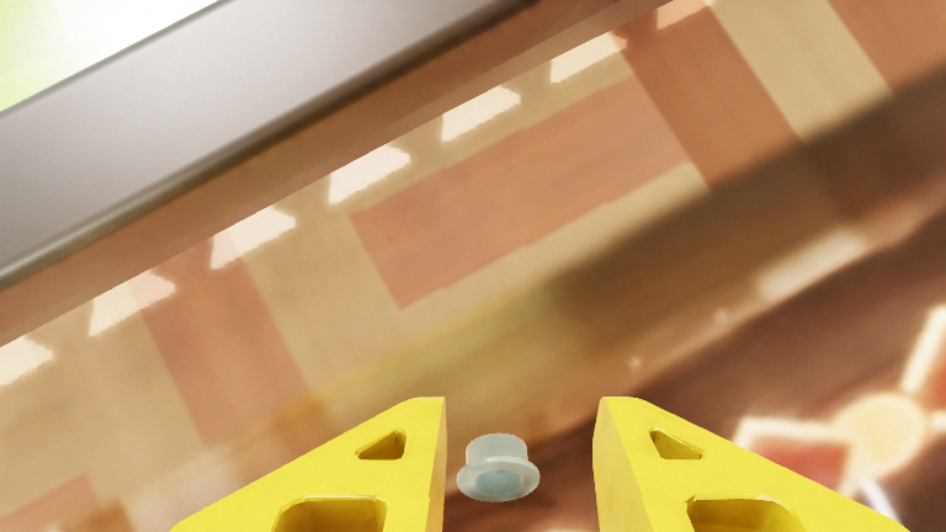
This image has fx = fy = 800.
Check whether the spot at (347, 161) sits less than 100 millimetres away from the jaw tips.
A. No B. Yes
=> B
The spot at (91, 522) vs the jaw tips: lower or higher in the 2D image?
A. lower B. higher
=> A
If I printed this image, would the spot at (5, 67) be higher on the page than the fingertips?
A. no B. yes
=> B
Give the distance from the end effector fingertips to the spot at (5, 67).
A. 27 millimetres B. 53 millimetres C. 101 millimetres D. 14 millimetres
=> C
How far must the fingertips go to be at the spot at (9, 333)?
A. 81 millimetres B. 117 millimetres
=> A
